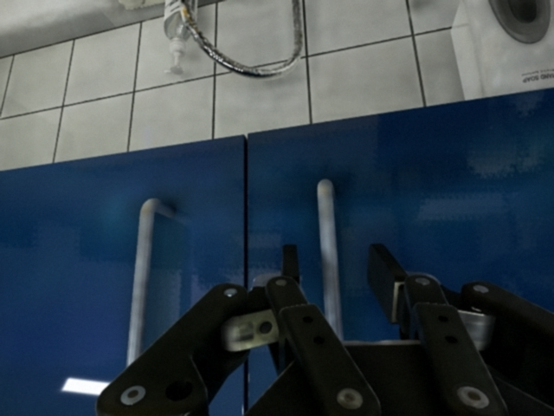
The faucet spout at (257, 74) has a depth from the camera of 20.8 in.
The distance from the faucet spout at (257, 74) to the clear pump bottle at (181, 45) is 9.7 in.
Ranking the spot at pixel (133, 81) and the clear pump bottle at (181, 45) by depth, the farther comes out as the spot at pixel (133, 81).
